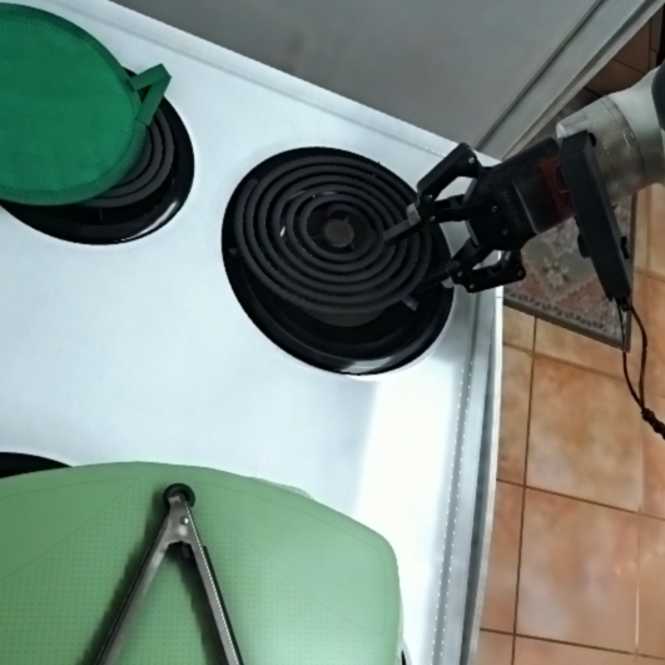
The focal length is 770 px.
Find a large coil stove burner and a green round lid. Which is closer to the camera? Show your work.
Large coil stove burner: at (341, 228), depth ≈ 74.7 cm
Green round lid: at (43, 100), depth ≈ 67.4 cm
Compare the depths: 67.4 < 74.7
Closer to the camera: green round lid
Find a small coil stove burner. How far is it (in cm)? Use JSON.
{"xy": [155, 133], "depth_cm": 71.6}
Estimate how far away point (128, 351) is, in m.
0.671
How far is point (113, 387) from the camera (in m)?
0.659
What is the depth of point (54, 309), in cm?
65.5
